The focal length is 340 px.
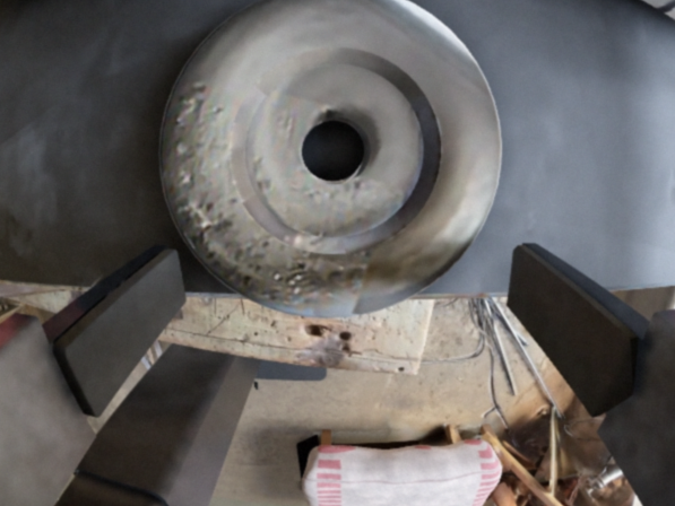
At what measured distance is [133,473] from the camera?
12.58 inches

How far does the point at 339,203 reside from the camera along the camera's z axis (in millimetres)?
81

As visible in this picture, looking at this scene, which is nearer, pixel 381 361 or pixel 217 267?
pixel 217 267

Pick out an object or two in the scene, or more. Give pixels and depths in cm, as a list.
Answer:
- metal rods (498, 308): 100.6 cm
- thick grey disc (443, 153): 7.5 cm

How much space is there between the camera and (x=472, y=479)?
0.818 metres

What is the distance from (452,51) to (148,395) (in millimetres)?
605

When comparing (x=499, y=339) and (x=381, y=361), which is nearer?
(x=381, y=361)

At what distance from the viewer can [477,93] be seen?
72 mm

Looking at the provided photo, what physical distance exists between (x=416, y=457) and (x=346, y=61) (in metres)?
1.083

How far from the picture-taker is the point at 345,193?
0.080 meters

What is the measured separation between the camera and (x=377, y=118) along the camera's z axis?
0.248ft

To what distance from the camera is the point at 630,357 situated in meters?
0.035

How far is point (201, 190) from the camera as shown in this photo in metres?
0.073

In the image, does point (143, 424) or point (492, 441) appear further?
point (492, 441)

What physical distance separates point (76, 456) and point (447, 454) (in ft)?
3.613

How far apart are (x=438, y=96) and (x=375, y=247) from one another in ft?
0.127

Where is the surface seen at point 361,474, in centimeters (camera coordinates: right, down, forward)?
(6.8, 64.4, 85.4)

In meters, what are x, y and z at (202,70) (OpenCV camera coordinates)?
(-0.030, -0.041, 0.065)
